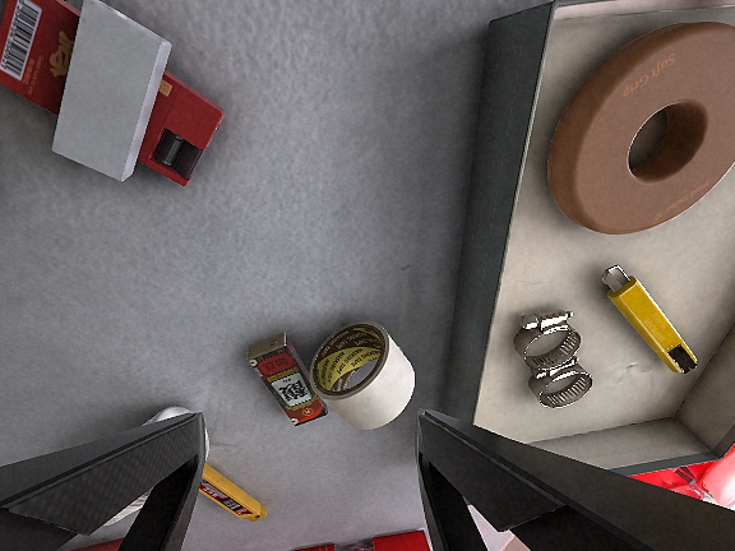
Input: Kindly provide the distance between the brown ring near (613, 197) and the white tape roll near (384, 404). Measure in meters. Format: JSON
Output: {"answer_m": 0.145}
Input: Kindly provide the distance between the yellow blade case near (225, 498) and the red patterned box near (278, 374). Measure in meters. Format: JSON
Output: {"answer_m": 0.132}
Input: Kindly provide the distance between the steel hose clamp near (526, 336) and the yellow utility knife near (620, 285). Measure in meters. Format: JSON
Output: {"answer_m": 0.057}
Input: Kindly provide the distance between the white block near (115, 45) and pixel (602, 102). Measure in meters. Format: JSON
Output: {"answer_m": 0.180}
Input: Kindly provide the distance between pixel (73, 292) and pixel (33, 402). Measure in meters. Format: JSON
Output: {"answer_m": 0.085}
